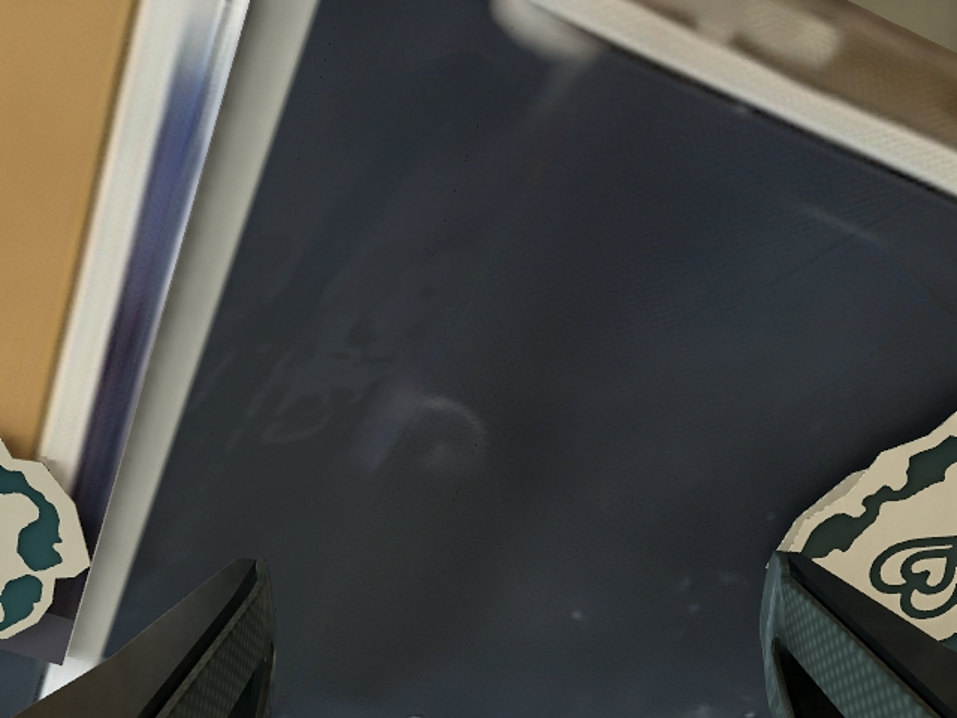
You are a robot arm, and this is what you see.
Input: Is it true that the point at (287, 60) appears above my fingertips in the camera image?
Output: yes
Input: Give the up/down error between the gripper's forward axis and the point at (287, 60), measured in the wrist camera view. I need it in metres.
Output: 0.065 m up
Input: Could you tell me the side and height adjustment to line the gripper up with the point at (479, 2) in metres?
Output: 0.006 m left, 0.074 m up
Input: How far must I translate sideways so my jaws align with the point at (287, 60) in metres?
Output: 0.035 m left
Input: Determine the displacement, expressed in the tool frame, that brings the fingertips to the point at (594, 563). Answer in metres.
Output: 0.016 m right, 0.028 m down, 0.044 m forward
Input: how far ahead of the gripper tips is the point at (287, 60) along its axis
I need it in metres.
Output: 0.046 m
